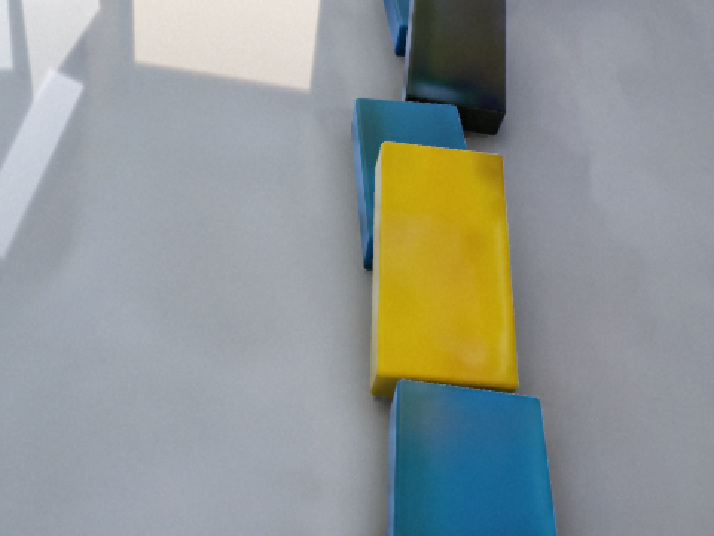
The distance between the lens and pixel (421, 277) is 14.6 centimeters.
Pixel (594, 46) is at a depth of 23.8 centimeters.
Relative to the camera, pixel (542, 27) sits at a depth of 24.2 centimeters.
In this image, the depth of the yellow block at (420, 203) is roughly 15.3 centimeters.
